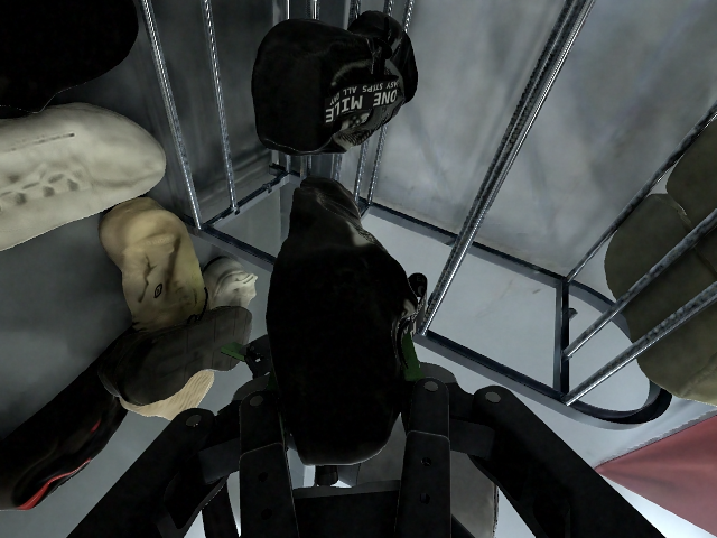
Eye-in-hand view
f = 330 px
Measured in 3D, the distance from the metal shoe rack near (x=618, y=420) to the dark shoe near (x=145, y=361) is 522 mm.
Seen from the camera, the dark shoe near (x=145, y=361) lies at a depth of 376 mm.
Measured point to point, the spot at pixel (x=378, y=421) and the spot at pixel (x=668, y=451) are 806 mm apart.
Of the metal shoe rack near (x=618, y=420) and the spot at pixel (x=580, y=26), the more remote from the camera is the metal shoe rack near (x=618, y=420).
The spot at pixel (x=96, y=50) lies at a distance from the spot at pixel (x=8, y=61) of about 65 mm.
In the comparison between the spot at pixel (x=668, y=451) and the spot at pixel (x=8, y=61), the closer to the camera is the spot at pixel (x=8, y=61).
